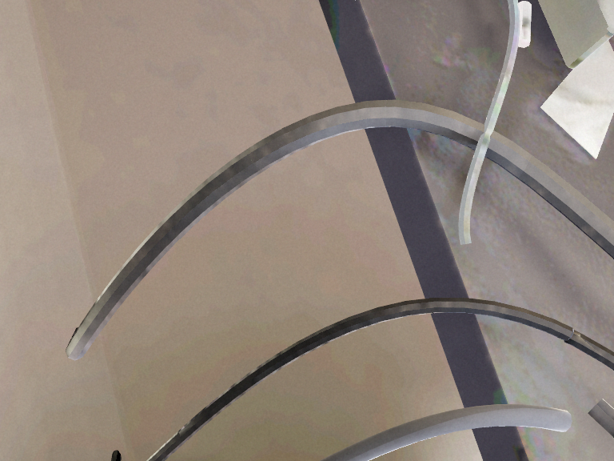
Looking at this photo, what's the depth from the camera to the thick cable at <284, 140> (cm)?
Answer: 60.8 cm
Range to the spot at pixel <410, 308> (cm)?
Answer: 57.5 cm
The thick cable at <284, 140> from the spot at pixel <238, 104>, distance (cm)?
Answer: 50.7 cm
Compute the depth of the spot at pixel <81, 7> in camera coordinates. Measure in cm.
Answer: 108.1 cm
